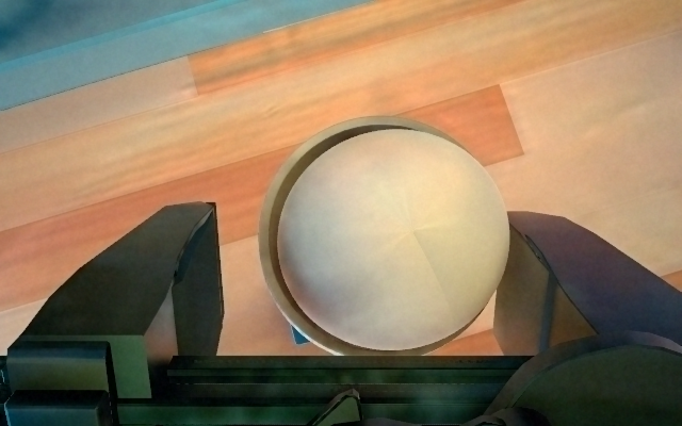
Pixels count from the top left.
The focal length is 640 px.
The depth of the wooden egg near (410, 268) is 96 millimeters.
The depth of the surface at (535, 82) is 255 millimeters.
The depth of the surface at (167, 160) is 252 millimeters.
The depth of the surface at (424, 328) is 101 millimeters.
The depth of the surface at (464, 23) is 259 millimeters.
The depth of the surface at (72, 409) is 73 millimeters.
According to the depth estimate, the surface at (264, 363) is 86 millimeters from the camera.
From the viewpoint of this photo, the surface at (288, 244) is 104 millimeters away.
